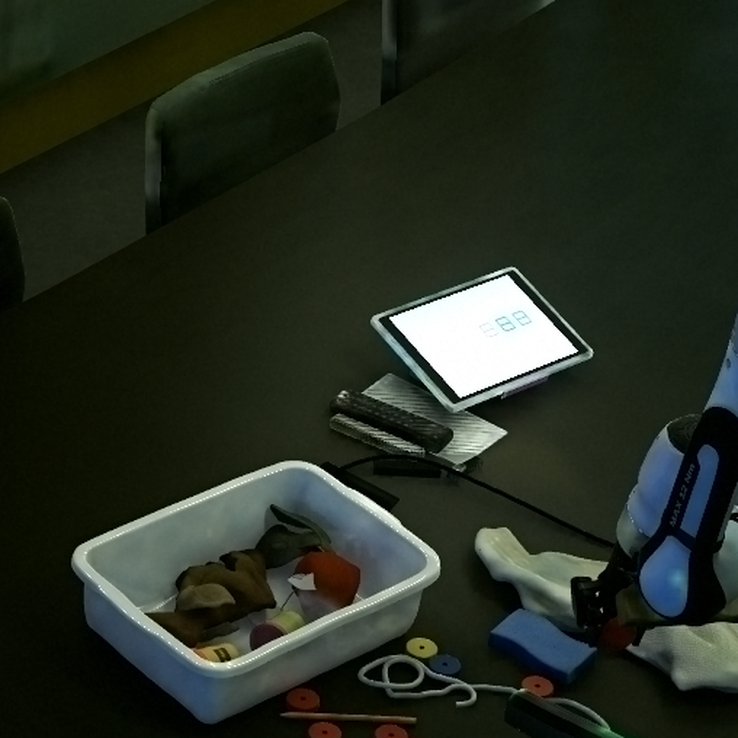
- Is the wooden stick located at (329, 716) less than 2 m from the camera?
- no
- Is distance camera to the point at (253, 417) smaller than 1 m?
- no
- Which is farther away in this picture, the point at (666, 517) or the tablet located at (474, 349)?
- the tablet located at (474, 349)
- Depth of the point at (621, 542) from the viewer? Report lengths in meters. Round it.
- 3.0 m
